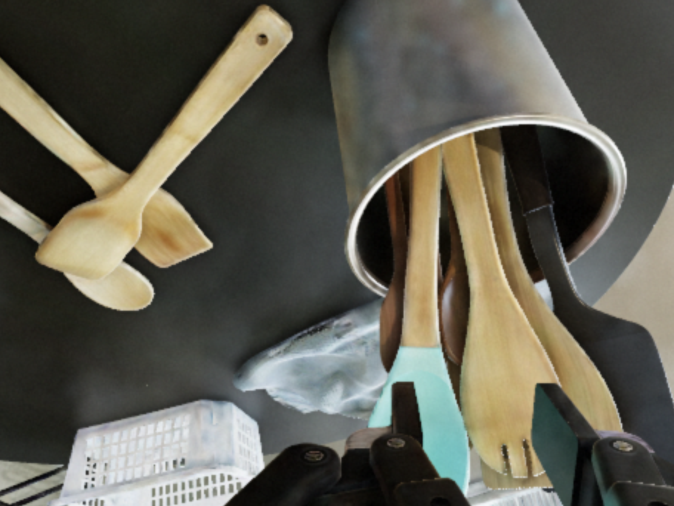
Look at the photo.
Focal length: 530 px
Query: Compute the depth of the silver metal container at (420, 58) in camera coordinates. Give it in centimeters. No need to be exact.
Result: Around 27 centimetres.
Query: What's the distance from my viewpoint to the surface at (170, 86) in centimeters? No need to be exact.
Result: Around 38 centimetres.
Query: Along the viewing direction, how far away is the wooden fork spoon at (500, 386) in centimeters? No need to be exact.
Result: Approximately 29 centimetres.
